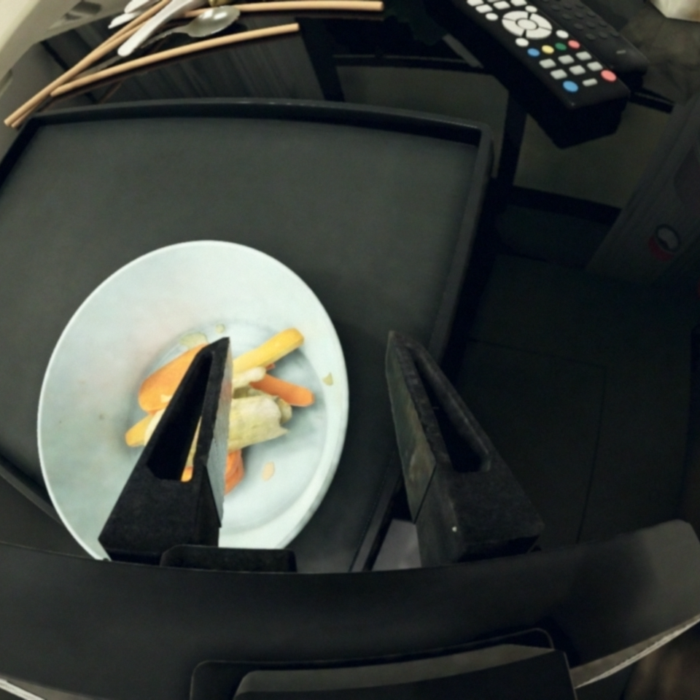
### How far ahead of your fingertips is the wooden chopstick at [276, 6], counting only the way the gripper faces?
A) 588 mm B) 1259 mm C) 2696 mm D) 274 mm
D) 274 mm

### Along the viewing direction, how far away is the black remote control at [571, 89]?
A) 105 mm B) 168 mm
B) 168 mm

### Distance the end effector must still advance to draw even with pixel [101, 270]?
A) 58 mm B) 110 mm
B) 110 mm

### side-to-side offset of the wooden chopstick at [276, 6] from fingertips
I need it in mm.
13 mm left

